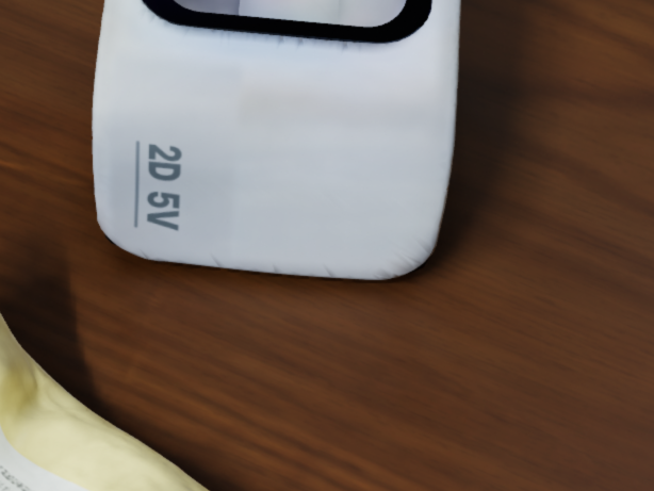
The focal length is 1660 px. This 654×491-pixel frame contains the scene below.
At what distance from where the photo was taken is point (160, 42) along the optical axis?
15.91 inches

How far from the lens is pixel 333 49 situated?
405mm

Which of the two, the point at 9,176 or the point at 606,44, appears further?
the point at 606,44

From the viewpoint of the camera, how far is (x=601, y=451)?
15.99 inches

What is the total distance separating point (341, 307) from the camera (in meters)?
0.432

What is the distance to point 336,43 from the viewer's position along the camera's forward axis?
0.406 metres

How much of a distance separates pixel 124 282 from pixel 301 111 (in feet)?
0.230

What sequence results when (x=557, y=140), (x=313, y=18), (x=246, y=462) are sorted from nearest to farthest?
(x=246, y=462) → (x=313, y=18) → (x=557, y=140)

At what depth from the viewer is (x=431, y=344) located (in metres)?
0.425

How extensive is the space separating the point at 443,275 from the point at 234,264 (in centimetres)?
5.6

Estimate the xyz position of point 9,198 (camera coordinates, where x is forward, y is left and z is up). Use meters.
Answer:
(0.450, 0.086, 0.013)

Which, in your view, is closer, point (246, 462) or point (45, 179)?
point (246, 462)

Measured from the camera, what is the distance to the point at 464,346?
0.426 m

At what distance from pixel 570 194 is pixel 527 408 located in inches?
3.06

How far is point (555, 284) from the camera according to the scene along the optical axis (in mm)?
442

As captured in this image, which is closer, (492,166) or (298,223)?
(298,223)

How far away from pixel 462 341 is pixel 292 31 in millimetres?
91

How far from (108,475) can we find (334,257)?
0.319 ft

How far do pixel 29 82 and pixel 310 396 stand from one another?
0.447ft

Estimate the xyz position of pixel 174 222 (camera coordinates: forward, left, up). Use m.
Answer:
(0.423, 0.039, 0.006)

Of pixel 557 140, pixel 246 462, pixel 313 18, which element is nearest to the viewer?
pixel 246 462

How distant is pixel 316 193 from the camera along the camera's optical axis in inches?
16.23

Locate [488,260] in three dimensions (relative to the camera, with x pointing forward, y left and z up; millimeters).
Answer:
(446, -44, -4)
